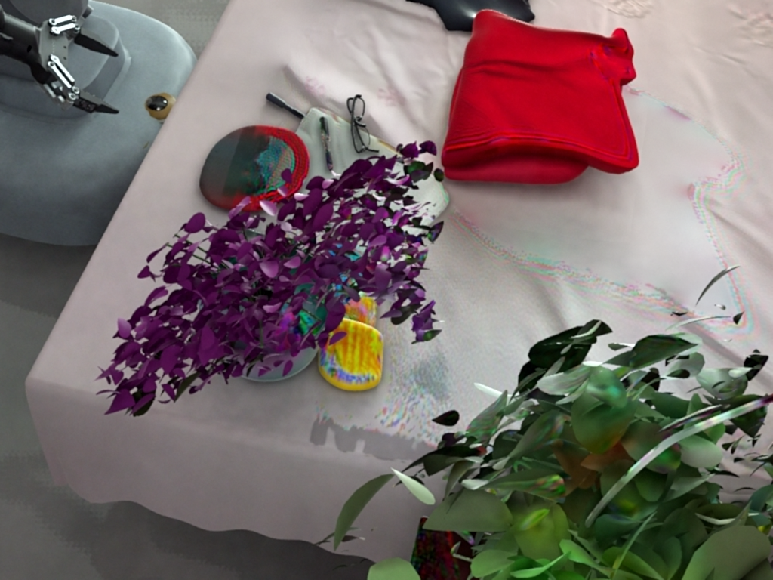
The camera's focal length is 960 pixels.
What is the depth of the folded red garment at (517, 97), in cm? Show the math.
True span ≈ 28.9 cm
Edges: (452, 94), (624, 102)
Apparent span = √((624 - 452)² + (102 - 94)²) = 172 px
Depth = focal length × true span / apparent span = 960 × 28.9 / 172 = 161.3 cm
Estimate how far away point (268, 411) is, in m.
1.319
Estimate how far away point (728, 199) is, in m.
1.607
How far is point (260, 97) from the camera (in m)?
1.654
